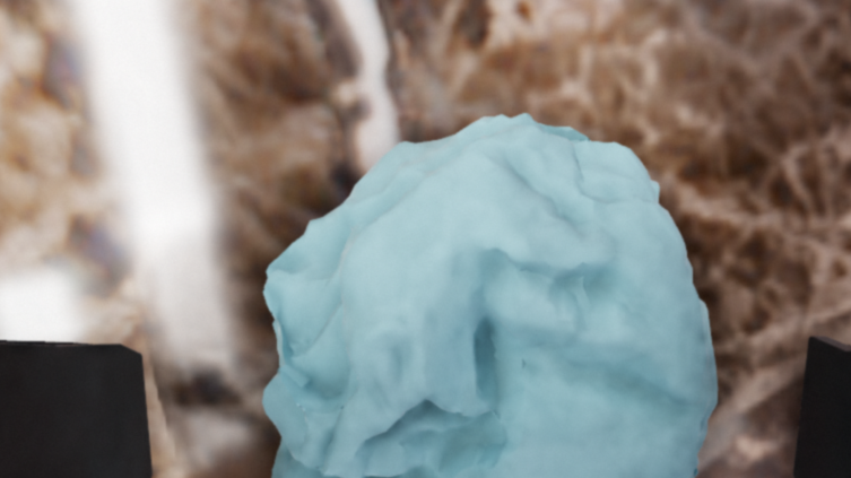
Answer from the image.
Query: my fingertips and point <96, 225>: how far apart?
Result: about 4.7cm
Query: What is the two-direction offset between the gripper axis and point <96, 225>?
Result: left by 4.2cm / up by 1.9cm
